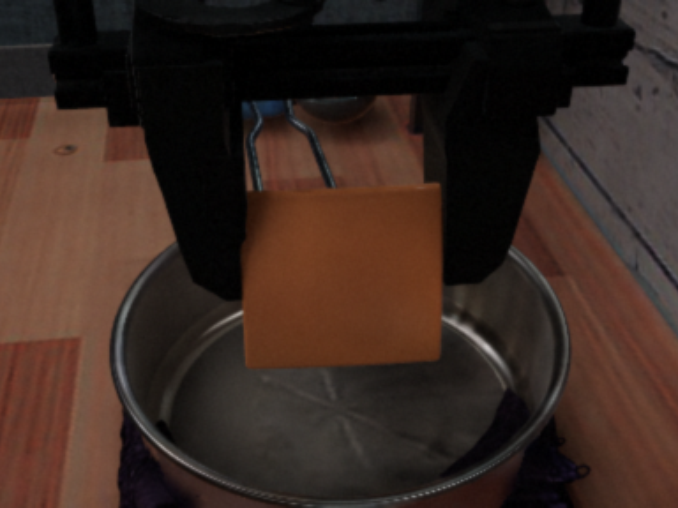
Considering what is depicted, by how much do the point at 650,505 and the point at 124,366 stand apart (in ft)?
0.41

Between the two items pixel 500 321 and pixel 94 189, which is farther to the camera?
pixel 94 189

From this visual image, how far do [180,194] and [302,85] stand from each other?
0.093 feet

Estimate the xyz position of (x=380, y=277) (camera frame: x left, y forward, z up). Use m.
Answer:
(-0.008, 0.171, -0.004)

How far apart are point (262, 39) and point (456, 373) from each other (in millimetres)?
107

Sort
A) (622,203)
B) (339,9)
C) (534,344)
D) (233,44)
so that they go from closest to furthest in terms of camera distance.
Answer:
(233,44), (534,344), (622,203), (339,9)

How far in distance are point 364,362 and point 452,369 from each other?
0.186ft

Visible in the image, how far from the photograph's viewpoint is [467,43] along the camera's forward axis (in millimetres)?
156

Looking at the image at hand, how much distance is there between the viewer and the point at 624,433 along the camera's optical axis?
0.23 metres

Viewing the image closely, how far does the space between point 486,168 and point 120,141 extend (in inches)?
9.34

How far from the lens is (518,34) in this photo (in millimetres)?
150

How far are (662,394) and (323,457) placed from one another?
9.8 cm

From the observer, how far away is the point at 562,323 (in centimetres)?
19.8

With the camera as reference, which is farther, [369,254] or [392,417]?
[392,417]

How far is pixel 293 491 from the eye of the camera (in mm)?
199

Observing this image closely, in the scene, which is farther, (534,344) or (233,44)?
(534,344)

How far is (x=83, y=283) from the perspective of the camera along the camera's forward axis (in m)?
0.29

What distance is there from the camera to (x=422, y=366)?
230 mm

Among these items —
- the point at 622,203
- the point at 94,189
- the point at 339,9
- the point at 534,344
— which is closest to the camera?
the point at 534,344

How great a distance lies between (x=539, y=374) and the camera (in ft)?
0.69

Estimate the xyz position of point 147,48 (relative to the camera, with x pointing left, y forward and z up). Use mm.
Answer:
(30, 143, 32)

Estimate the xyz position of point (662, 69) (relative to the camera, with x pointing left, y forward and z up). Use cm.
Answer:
(-9.2, 26.2, 5.3)

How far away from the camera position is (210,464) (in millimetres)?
205
